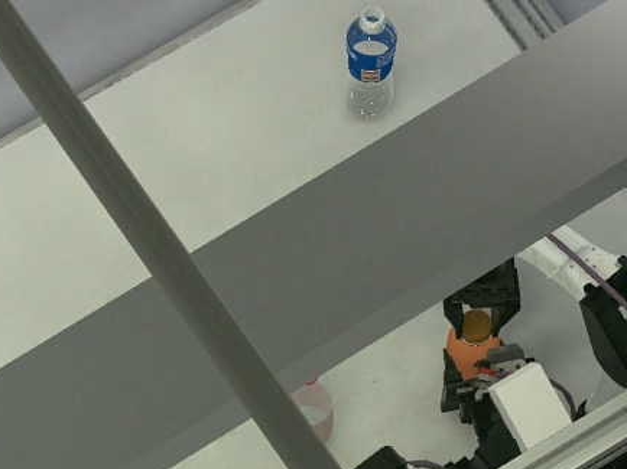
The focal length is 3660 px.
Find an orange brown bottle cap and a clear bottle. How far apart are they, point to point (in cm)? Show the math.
Orange brown bottle cap: at (478, 319), depth: about 440.6 cm
Clear bottle: at (382, 35), depth: about 450.2 cm
Offset in the image plane: about 36.6 cm
Depth offset = 450.2 - 440.6 = 9.6 cm
Distance = sqrt(offset in the image plane^2 + depth offset^2) = sqrt(36.6^2 + 9.6^2) = 37.8 cm
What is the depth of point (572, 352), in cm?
451.4
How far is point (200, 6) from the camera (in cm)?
471.5
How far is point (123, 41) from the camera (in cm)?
467.6
